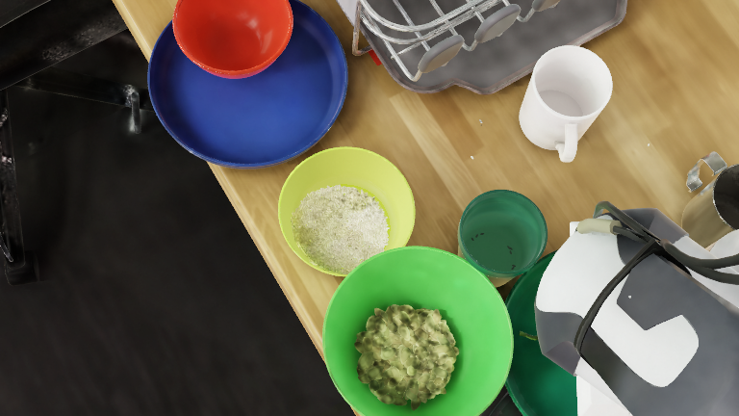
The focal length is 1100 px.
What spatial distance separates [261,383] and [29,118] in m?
0.593

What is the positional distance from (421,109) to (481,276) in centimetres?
20.0

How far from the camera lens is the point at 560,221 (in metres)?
1.013

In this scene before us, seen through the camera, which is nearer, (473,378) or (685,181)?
(473,378)

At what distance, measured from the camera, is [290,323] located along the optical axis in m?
1.738

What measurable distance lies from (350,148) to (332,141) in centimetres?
5.6

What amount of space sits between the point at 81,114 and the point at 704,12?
1.103 metres

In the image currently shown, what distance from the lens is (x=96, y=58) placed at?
1.871 meters

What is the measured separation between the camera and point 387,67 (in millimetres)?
1025

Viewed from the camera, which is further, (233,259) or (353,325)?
(233,259)

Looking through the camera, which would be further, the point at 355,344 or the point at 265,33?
the point at 265,33

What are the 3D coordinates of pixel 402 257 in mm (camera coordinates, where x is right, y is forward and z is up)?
(28, 934, -42)

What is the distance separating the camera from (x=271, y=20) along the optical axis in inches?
40.93

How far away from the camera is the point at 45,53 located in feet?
4.510

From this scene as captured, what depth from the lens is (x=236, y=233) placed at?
178.2cm

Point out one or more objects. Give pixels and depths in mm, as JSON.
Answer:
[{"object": "pumpkin seeds", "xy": [429, 387], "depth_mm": 938}, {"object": "dish rack", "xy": [432, 60], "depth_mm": 925}, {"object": "yellow bowl", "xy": [369, 164], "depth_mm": 989}, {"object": "white cup", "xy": [564, 104], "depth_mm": 1050}, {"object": "dark green cup", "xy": [500, 222], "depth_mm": 983}]

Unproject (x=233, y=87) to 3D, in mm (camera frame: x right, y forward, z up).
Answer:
(-129, 1035, 114)

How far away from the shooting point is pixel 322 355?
978 mm
